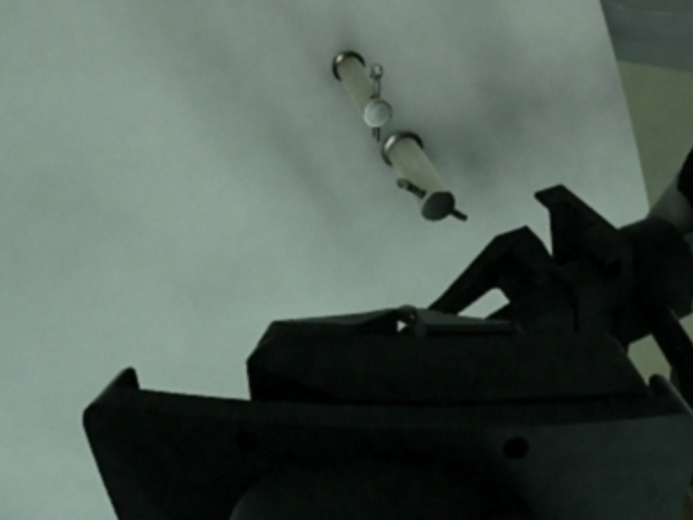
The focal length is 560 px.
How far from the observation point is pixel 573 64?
0.321 metres

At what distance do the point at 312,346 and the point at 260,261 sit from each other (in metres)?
0.271

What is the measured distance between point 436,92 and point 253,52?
111 mm

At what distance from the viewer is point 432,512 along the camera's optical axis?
0.067 metres

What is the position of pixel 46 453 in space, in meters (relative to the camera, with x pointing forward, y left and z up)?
(0.455, 0.286, -0.185)

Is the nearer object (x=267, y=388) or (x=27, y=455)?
(x=267, y=388)

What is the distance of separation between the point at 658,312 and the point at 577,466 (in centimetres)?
17.6

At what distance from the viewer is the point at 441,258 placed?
16.00 inches

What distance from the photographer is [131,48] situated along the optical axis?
0.258 metres

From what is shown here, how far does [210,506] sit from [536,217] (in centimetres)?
36.6

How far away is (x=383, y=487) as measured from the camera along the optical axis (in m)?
0.071

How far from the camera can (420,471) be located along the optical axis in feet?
0.244

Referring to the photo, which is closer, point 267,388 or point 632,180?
point 267,388

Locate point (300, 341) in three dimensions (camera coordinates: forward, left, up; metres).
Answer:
(0.103, 0.009, -0.015)

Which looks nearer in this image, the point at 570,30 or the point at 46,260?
the point at 570,30

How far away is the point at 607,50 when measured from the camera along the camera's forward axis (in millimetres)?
319

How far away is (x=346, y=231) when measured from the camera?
1.210 feet
